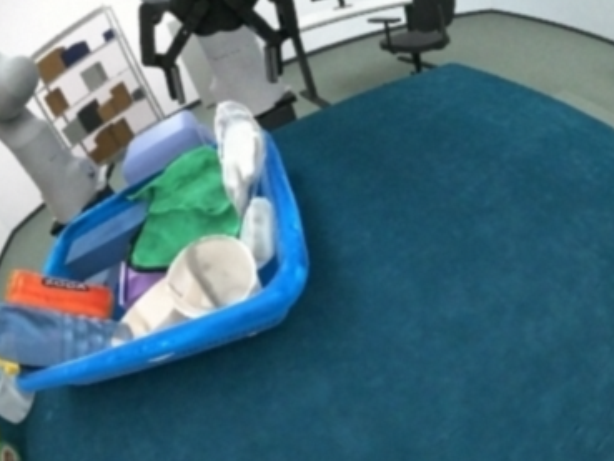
**Question:** The spot at (32, 378) is how far from the camera? Roughly is fine.
**Answer:** 20 centimeters

**Question:** Which is the more faraway one, the blue box located at (84, 267) or the clear bottle located at (37, 346)?
**Answer:** The blue box

**Question:** Work out how far the white cup located at (217, 273) is from the camera's viewpoint. Roughly is fine.
**Answer:** 28 centimeters

**Question:** From where this photo was taken, how far away is the white packet located at (242, 135)? Roughly is fine.
**Answer:** 26 centimeters

